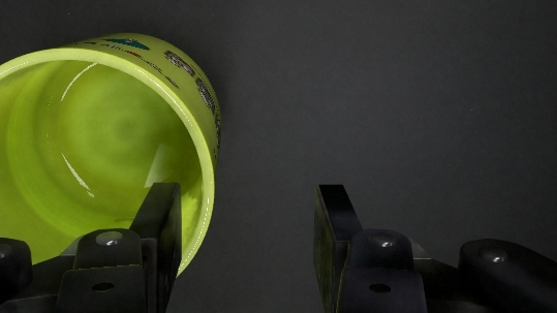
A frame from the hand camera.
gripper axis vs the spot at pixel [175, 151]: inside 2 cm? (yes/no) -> no
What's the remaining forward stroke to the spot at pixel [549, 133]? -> approx. 13.2 cm
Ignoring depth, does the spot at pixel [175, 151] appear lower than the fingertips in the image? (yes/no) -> no
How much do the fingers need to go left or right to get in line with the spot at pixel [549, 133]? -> right: 13.9 cm
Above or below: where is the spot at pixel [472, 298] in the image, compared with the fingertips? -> below
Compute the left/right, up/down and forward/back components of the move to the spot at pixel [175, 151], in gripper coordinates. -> left: 3.4 cm; down: 1.3 cm; forward: 12.1 cm
